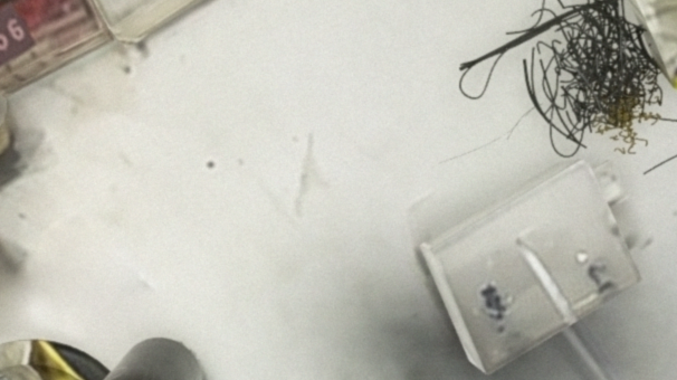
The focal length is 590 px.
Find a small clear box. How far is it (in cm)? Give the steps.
Location: (508, 282)
Edges: (449, 312), (613, 214)
Span in pixels = √((613 - 449)² + (312 - 214)²) = 191 px
Physical span ≈ 6.0 cm
Distance = focal length × physical span / span in pixels = 590 × 6.0 / 191 = 18.5 cm
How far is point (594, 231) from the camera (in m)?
0.192
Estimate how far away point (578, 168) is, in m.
0.189
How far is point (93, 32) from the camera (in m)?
0.183
